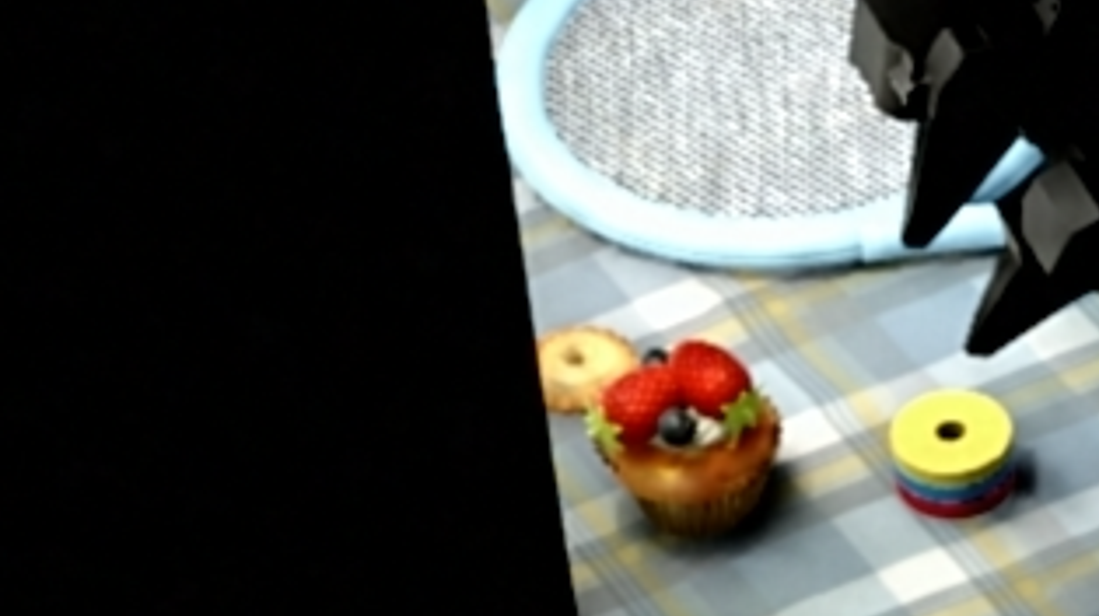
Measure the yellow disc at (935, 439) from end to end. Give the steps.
Real size ≈ 4.3 cm
Opposite edges: (893, 439), (1011, 439)
Size in pixels = 1011 − 893 = 118 px
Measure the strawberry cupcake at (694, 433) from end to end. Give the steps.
Real size ≈ 5.9 cm
Opposite edges: (628, 489), (752, 386)
Size in pixels = √((752 − 628)² + (489 − 386)²) = 161 px
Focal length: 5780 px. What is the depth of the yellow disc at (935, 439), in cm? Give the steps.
Distance from the camera = focal length × real size / size in pixels = 5780 × 4.3 / 118 = 210.6 cm
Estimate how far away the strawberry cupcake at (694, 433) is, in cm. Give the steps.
Distance from the camera = focal length × real size / size in pixels = 5780 × 5.9 / 161 = 211.8 cm
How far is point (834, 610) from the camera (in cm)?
208.3
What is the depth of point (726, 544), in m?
2.11
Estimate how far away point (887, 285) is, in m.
2.21
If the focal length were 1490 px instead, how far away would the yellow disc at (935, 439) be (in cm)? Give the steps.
Distance from the camera = focal length × real size / size in pixels = 1490 × 4.3 / 118 = 54.3 cm
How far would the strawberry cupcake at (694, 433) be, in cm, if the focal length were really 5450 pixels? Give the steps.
Distance from the camera = focal length × real size / size in pixels = 5450 × 5.9 / 161 = 199.7 cm
